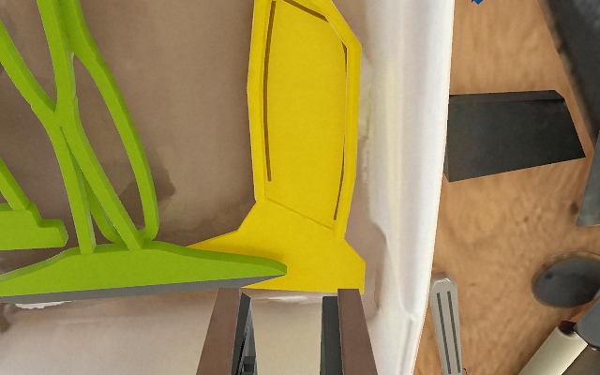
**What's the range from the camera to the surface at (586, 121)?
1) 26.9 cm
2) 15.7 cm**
1) 26.9 cm

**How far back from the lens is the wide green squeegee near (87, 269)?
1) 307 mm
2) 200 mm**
1) 307 mm

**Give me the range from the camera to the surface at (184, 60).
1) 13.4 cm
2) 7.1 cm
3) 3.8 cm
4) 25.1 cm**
4) 25.1 cm

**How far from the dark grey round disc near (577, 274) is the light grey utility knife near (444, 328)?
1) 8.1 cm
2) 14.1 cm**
1) 8.1 cm

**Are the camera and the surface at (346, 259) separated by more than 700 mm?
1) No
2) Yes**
1) No

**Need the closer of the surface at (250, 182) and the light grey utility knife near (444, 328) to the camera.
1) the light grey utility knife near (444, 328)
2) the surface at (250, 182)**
2) the surface at (250, 182)

